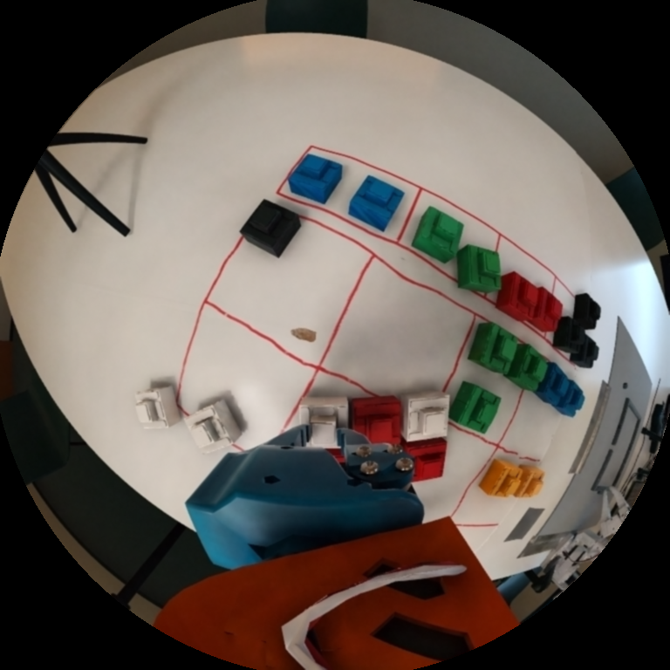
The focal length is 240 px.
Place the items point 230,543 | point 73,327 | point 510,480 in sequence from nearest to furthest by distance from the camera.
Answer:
1. point 230,543
2. point 510,480
3. point 73,327

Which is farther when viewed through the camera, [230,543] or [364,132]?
[364,132]

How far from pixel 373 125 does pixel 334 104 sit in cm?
5.8

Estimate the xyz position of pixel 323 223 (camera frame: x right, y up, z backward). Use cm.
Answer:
(-0.9, 8.8, -17.3)

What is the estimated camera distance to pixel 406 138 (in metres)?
0.177

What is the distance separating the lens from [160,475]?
165 mm

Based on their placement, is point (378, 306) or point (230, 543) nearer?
point (230, 543)

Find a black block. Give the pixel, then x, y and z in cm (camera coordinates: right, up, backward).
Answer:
(565, 342), at (22.8, -0.7, -15.5)

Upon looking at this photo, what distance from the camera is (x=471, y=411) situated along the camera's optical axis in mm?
150

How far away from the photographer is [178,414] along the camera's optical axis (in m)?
0.165

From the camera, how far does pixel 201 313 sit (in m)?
0.170

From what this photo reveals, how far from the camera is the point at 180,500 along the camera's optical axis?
0.541 ft

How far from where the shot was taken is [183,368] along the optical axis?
0.169 meters

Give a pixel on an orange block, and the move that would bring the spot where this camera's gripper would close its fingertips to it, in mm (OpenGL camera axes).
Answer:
(502, 477), offset (154, -70, -7)

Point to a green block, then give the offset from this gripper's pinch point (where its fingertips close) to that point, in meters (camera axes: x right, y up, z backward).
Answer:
(499,349), offset (0.122, 0.049, -0.002)

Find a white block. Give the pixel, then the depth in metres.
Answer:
(222, 424), 0.149 metres

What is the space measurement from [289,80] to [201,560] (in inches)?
84.06

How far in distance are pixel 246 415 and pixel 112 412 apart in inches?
6.75

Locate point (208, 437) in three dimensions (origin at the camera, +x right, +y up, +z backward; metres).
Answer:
(-0.087, -0.071, -0.137)

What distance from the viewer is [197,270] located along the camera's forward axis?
0.170 metres

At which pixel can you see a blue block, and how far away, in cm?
(380,206), 15.3 cm

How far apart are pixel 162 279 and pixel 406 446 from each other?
0.804 feet
